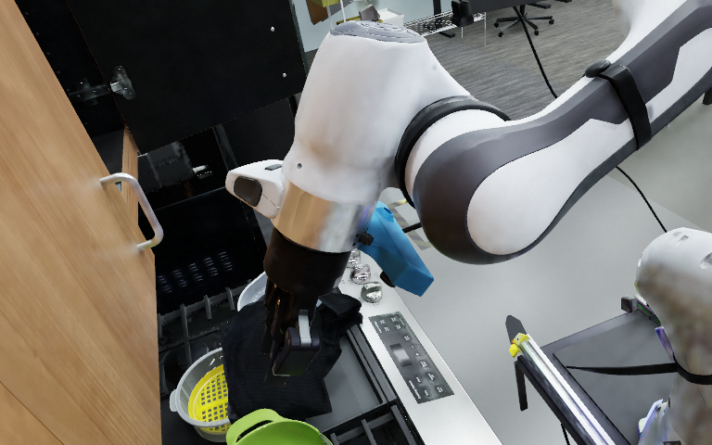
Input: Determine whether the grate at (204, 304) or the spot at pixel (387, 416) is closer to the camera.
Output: the spot at pixel (387, 416)
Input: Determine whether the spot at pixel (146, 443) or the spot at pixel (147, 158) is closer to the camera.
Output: the spot at pixel (146, 443)
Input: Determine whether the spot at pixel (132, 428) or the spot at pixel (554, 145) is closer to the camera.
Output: the spot at pixel (554, 145)
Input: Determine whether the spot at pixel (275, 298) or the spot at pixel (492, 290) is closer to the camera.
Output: the spot at pixel (275, 298)
